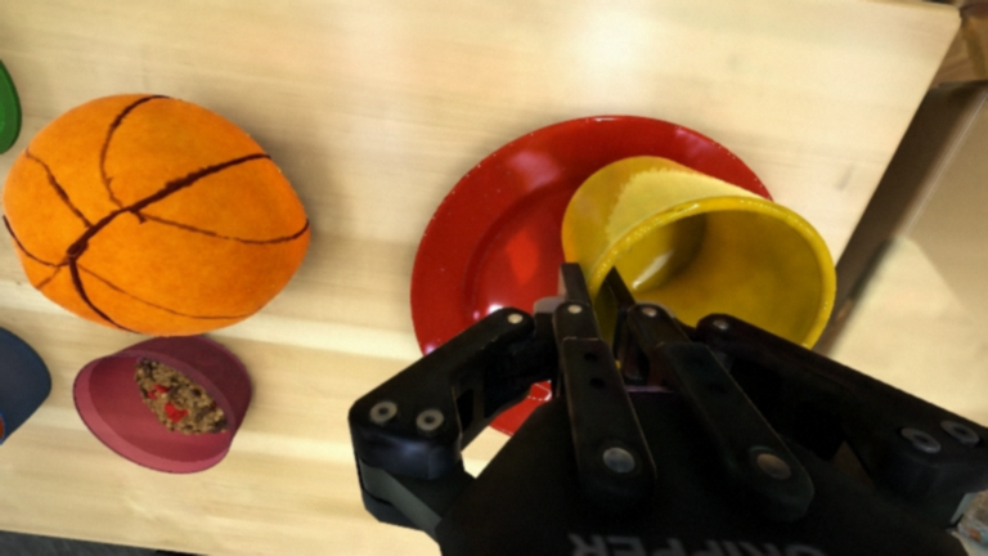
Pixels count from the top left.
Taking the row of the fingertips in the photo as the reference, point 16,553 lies below it.
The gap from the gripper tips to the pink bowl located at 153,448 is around 39.7 centimeters.
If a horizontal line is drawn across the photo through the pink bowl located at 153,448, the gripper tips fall above it.
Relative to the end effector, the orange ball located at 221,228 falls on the left.
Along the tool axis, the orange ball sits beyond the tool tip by 3.8 centimeters.
